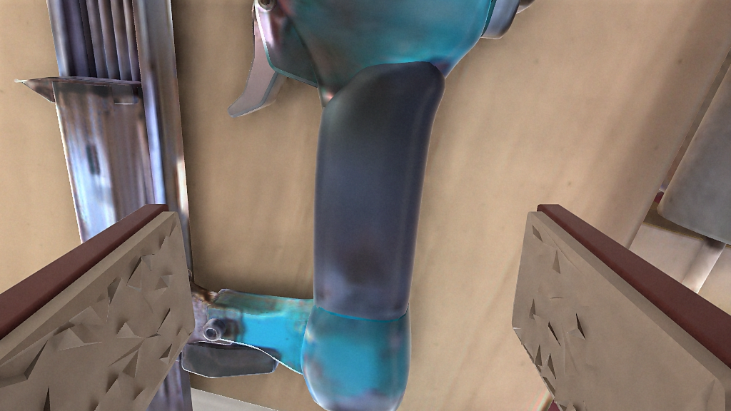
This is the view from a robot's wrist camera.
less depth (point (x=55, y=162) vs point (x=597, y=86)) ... point (x=597, y=86)
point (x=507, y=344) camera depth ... 0.189 metres
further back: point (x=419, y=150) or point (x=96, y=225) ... point (x=96, y=225)
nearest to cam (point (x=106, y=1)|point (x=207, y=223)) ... point (x=106, y=1)
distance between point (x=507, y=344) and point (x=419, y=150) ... 0.113 metres
